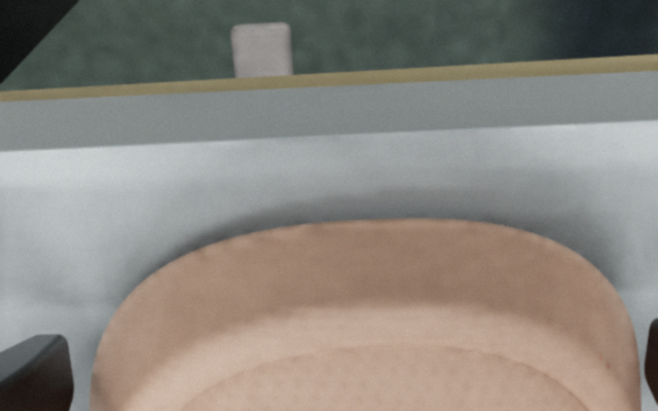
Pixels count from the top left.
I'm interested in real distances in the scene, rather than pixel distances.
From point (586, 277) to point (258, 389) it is 4.5 centimeters.
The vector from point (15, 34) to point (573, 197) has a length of 47.3 centimeters.
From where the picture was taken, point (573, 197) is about 11.0 centimeters away.
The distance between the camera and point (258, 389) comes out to 9.4 centimeters.
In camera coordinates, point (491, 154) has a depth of 10.6 centimeters.
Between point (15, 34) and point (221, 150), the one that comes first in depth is point (221, 150).
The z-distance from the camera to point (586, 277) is 9.6 centimeters.
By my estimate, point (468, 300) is 8.6 centimeters from the camera.
